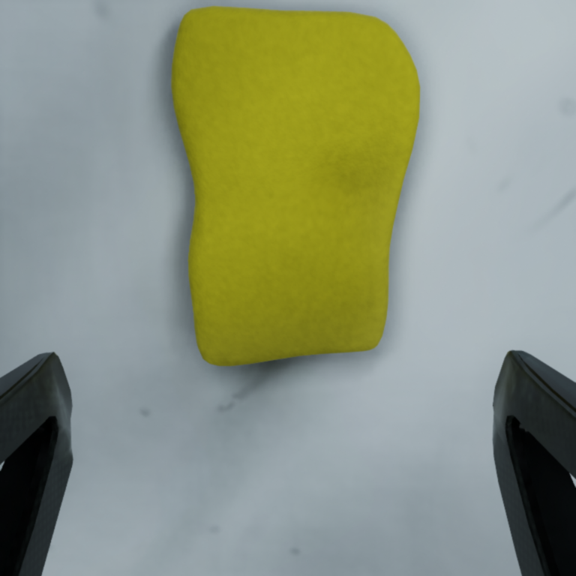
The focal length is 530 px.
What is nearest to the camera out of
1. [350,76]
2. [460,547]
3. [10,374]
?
[10,374]

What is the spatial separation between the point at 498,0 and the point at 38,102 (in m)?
0.128

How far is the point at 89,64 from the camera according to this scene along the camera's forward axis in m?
0.146

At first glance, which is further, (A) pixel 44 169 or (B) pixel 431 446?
(B) pixel 431 446

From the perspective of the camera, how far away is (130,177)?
15.7 centimetres

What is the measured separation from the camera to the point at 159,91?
0.488 feet

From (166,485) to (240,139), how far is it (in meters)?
0.133

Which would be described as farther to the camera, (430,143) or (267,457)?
(267,457)

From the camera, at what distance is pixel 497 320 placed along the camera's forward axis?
6.96 inches

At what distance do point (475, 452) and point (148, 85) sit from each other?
0.545ft

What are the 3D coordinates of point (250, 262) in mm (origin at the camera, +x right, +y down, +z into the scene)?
(-10, -7, 146)

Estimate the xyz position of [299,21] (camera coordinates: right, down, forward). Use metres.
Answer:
(0.003, -0.063, 0.126)

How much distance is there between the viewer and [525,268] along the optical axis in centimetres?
17.0

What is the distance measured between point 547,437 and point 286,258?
0.081 m

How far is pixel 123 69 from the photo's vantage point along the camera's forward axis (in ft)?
0.480

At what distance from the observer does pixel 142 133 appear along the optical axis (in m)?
0.153

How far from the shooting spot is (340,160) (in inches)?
5.53
